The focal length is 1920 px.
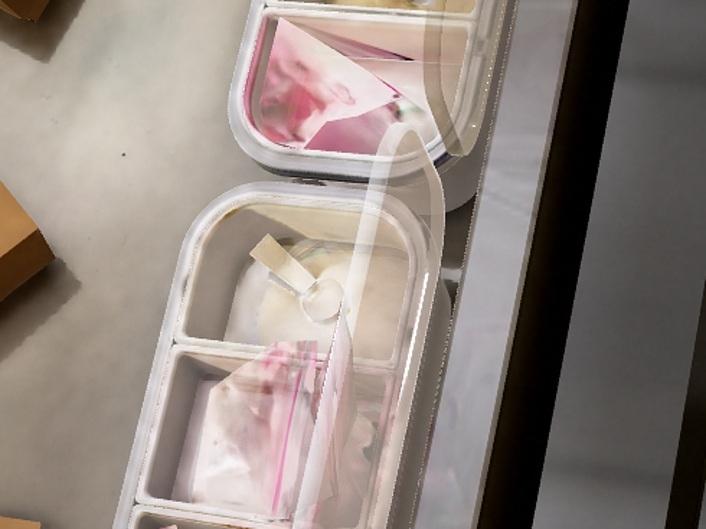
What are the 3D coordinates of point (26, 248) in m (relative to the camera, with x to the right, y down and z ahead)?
(-0.170, -0.008, 1.001)

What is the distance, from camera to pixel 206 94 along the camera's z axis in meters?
1.05

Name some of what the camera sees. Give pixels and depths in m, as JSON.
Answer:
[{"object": "white condiment box", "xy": [355, 480], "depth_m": 0.793}, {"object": "beige spoon", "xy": [273, 254], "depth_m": 0.940}]

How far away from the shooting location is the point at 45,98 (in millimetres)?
1084

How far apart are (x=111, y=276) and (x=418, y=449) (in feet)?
0.69

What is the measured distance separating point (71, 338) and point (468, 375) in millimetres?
269

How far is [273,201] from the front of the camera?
0.93 meters

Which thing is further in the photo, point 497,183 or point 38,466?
point 38,466

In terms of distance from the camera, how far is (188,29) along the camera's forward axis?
1.07 meters

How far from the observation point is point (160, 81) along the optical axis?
1.06 m

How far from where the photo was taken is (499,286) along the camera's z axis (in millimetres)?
858

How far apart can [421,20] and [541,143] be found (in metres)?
0.10

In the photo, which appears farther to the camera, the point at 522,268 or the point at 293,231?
the point at 293,231

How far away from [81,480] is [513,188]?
28.6 cm

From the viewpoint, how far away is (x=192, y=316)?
93.0cm

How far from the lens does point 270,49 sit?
0.97 meters

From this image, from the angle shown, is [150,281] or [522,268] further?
[150,281]

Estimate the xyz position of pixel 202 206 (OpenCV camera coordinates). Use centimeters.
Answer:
(-8.1, -3.1, 102.9)
